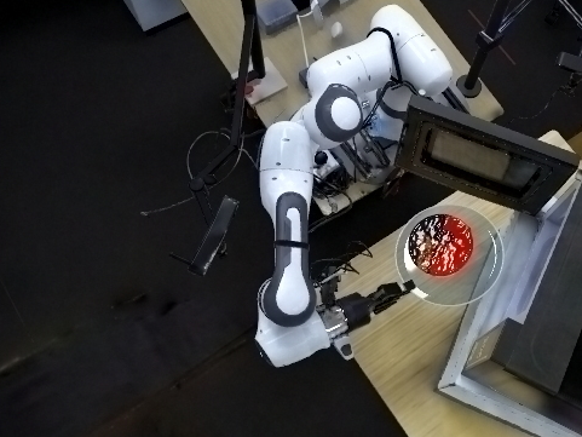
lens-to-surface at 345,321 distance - 3.9 ft
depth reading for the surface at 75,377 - 7.6 ft
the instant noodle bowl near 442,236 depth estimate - 4.0 ft
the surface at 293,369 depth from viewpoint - 7.4 ft
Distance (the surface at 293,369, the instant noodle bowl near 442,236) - 4.0 ft
